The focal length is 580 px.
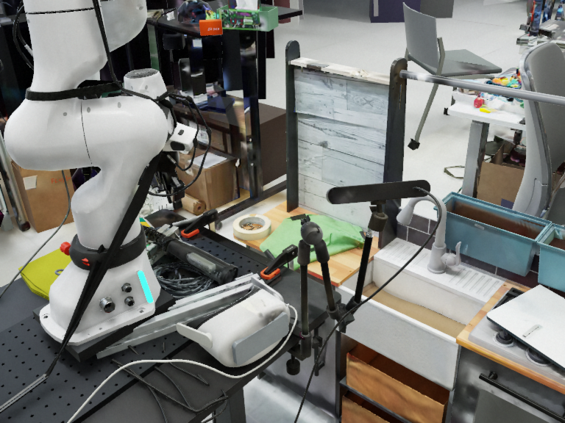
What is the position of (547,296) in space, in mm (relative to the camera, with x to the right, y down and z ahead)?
(616, 197, 1346)

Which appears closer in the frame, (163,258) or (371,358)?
(163,258)

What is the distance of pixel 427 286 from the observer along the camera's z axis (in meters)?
1.509

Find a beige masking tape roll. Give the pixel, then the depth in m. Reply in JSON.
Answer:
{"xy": [260, 219], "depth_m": 1.743}

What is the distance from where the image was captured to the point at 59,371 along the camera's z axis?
1023 millimetres

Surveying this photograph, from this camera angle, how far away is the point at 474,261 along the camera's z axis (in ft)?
4.984

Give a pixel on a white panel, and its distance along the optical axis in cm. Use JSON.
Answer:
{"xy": [535, 330], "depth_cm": 124.6}

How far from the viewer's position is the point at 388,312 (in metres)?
1.411

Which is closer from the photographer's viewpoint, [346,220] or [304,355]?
[304,355]

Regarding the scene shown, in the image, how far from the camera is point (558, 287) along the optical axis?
1.353 metres

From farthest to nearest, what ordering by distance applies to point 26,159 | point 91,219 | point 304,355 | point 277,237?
1. point 277,237
2. point 304,355
3. point 91,219
4. point 26,159

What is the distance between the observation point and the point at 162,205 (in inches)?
111.40

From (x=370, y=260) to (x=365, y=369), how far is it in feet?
0.971

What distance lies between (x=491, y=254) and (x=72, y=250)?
3.219 ft

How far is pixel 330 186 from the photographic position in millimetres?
1721

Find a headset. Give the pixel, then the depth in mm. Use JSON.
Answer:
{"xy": [236, 339], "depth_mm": 983}

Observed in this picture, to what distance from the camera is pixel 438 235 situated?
1.465 metres

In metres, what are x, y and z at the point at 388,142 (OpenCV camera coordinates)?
(0.270, -0.175, 1.472)

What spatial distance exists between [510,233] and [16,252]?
88.80 inches

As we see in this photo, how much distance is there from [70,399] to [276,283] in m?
0.469
